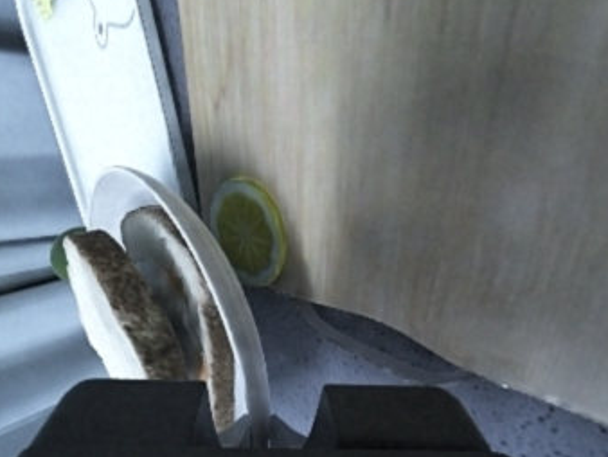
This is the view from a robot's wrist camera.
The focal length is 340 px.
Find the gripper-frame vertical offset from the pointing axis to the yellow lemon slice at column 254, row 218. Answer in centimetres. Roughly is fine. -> Up 8 cm
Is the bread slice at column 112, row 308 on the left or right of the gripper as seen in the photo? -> Left
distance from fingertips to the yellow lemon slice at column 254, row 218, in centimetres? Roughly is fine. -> 10 cm
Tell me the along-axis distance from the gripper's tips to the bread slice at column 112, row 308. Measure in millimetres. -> 12 mm
